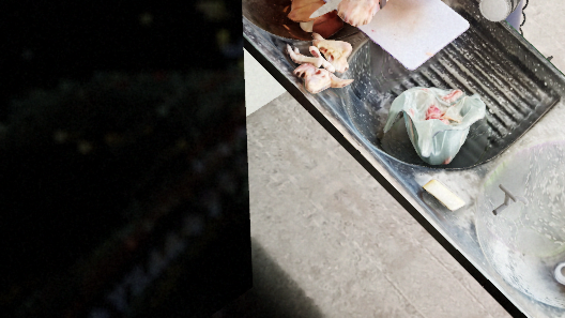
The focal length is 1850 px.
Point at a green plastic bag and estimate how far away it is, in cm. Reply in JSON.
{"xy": [431, 137], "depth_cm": 426.3}
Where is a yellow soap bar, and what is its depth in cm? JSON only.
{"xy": [429, 186], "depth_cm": 414.3}
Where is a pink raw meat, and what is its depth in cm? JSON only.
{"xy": [353, 11], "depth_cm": 436.9}
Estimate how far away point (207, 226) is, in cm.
457.4
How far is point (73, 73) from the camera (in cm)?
377.4
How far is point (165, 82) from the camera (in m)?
4.027
